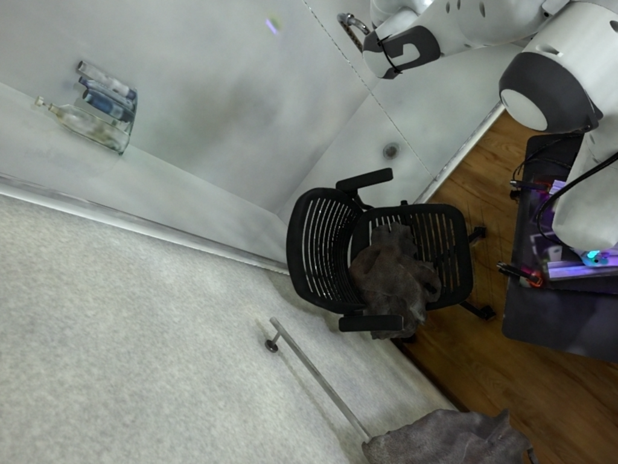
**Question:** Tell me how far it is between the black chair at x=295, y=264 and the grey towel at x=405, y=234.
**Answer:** 19.6 inches

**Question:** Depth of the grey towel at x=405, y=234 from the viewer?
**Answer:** 59.7 inches

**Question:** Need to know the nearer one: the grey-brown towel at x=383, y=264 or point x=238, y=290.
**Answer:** point x=238, y=290

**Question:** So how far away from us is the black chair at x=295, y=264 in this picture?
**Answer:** 51.3 inches

